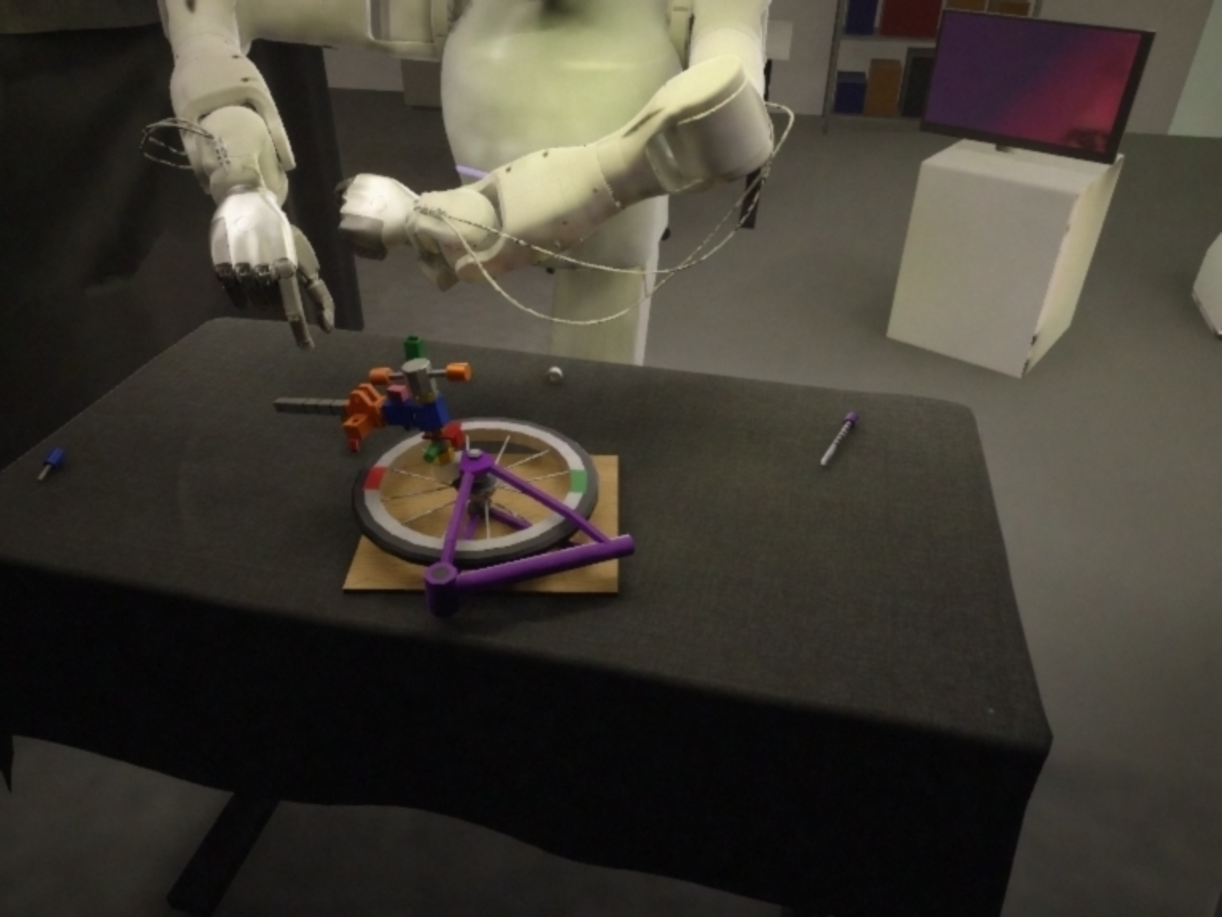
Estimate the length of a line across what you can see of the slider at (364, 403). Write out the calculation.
True size ≈ 6.0 cm
Opposite edges: (364, 384), (364, 437)
Apparent size = 437 − 384 = 53 px
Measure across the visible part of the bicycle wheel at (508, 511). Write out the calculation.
True size ≈ 29.7 cm
Opposite edges: (359, 528), (617, 499)
Apparent size = √((617 − 359)² + (528 − 499)²) = 260 px
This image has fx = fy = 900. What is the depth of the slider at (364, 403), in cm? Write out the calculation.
Distance from the camera = focal length × true size / apparent size = 900 × 6.0 / 53 = 101.9 cm
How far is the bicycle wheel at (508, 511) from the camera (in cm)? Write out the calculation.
Distance from the camera = focal length × true size / apparent size = 900 × 29.7 / 260 = 102.8 cm
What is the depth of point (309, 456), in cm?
115.1
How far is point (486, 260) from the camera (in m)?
1.07
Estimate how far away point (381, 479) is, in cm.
101.7
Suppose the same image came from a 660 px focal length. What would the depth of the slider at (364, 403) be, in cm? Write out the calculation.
Distance from the camera = focal length × true size / apparent size = 660 × 6.0 / 53 = 74.7 cm
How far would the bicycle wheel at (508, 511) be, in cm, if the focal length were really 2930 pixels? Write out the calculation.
Distance from the camera = focal length × true size / apparent size = 2930 × 29.7 / 260 = 334.7 cm
